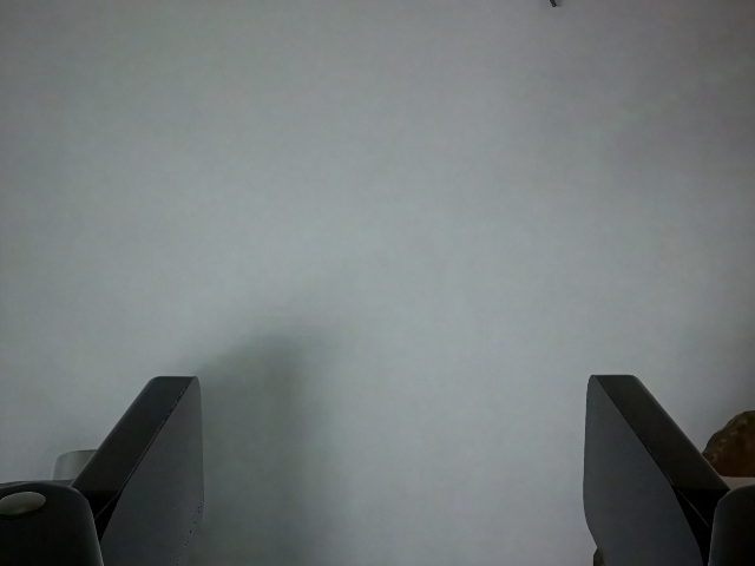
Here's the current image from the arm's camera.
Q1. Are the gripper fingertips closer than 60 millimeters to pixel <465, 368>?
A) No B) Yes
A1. A

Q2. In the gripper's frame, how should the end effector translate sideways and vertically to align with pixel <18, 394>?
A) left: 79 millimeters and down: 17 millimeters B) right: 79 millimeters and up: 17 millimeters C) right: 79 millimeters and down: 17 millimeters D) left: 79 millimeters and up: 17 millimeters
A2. A

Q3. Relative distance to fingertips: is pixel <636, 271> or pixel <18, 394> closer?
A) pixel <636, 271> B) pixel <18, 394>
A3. B

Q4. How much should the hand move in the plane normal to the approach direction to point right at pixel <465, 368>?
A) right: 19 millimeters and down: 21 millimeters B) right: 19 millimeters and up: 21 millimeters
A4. A

